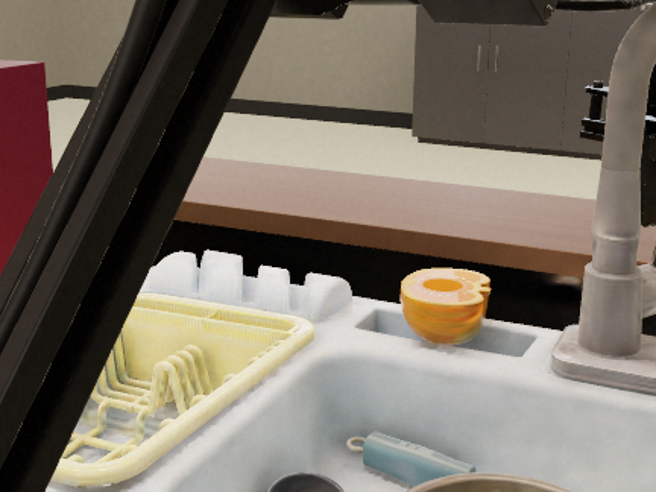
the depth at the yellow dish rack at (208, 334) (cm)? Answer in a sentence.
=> The camera is separated from the yellow dish rack at (208, 334) by 50.4 cm.
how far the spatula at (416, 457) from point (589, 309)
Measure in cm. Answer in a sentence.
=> The distance from the spatula at (416, 457) to point (589, 309) is 11.3 cm.
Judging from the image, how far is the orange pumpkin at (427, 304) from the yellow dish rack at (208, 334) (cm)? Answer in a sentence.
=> The direct distance between the orange pumpkin at (427, 304) and the yellow dish rack at (208, 334) works out to 12.2 cm.
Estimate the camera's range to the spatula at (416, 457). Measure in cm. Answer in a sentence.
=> The camera is separated from the spatula at (416, 457) by 45.7 cm.
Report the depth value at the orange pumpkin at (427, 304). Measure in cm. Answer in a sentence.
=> From where the picture was taken, the orange pumpkin at (427, 304) is about 47.1 cm away.
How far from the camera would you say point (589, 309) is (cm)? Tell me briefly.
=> Point (589, 309) appears at a camera distance of 45.6 cm.
